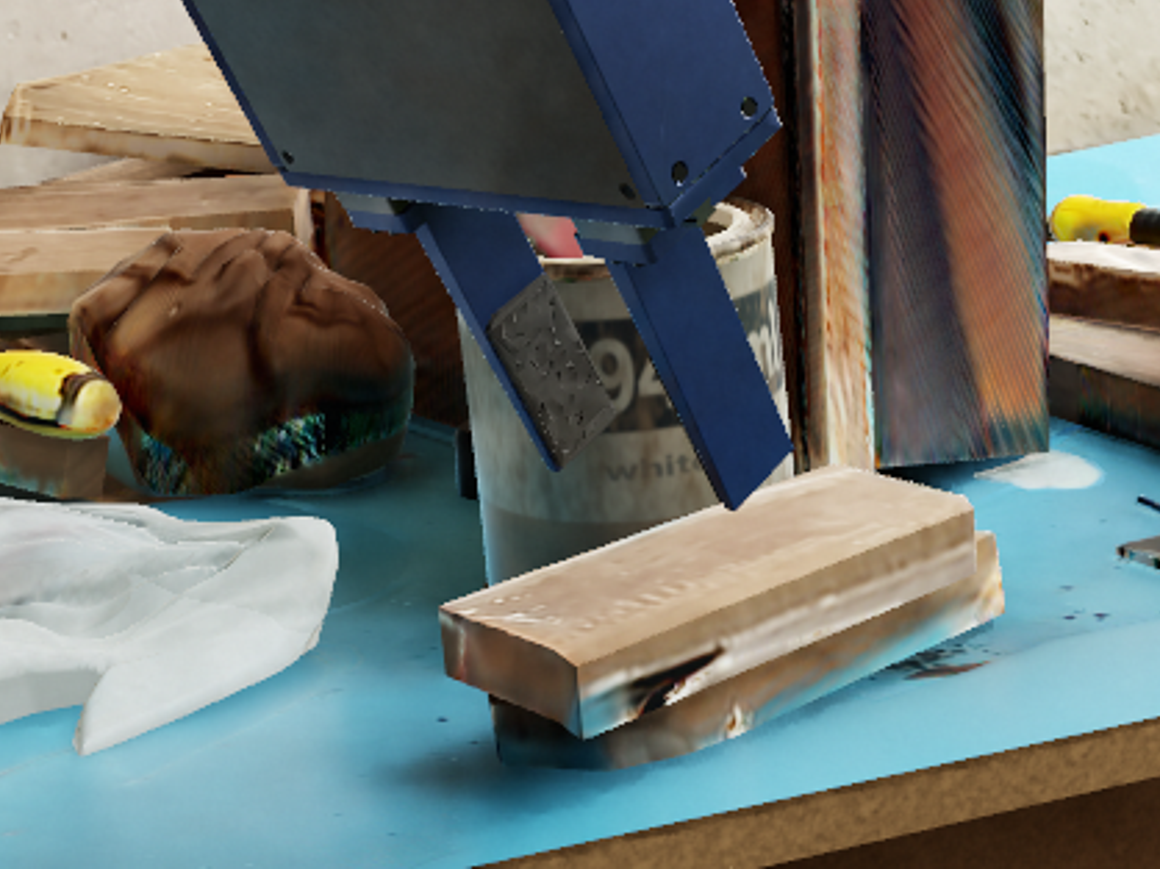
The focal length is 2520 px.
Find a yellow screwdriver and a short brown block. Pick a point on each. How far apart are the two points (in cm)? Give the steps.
Yellow screwdriver: pixel (48, 381), depth ≈ 93.6 cm
Short brown block: pixel (506, 637), depth ≈ 66.1 cm
Offset across the image ≈ 20.2 cm
Depth offset = 93.6 − 66.1 = 27.5 cm
Distance = √(offset across the image² + depth offset²) = √(20.2² + 27.5²) = 34.1 cm
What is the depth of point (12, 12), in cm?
121.6
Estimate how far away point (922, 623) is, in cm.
75.4
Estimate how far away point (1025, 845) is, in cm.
80.7
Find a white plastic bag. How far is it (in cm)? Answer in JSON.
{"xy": [187, 595], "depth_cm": 77.6}
